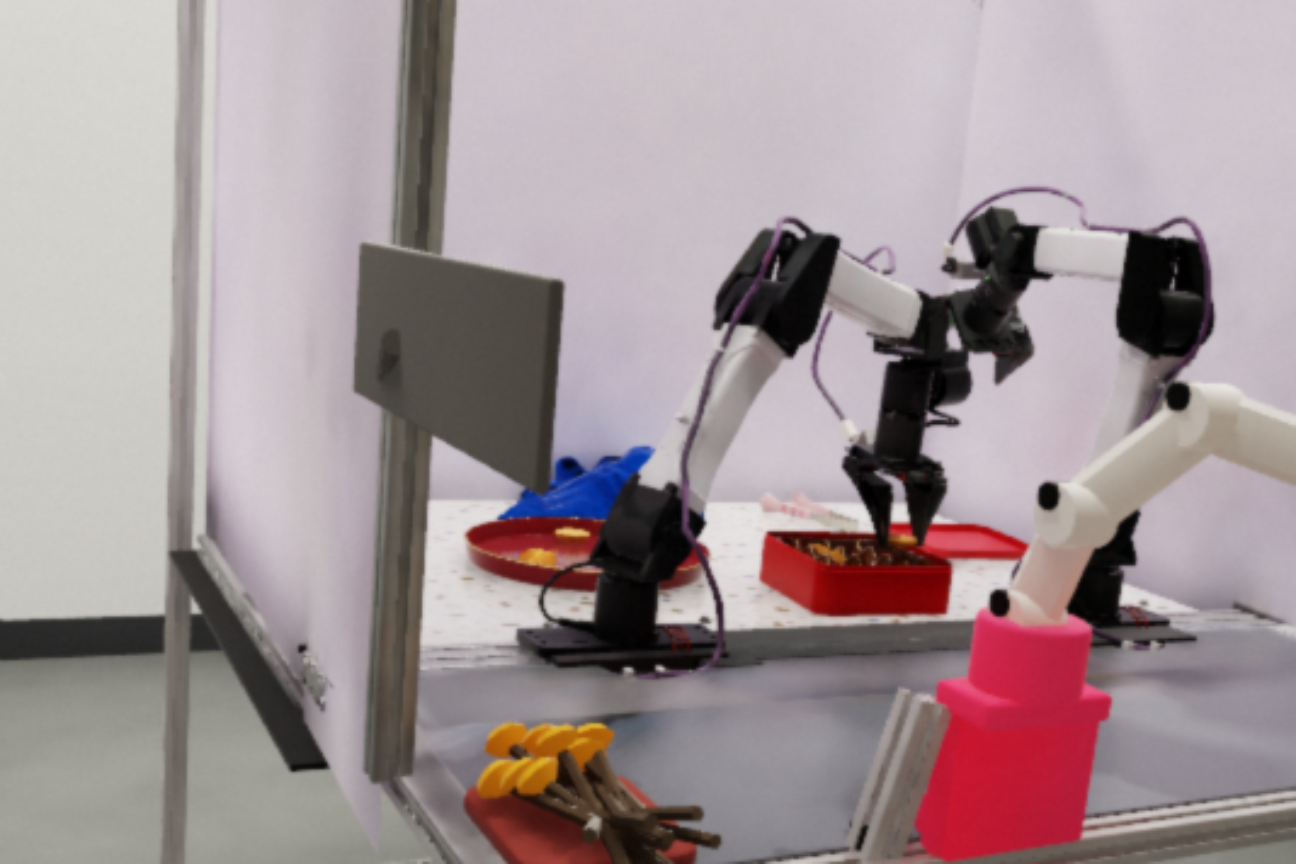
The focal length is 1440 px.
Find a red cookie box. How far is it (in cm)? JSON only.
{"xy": [809, 583], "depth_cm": 167.5}
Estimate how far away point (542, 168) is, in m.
2.090
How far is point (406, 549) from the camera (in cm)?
102.0
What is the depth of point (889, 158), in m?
2.369
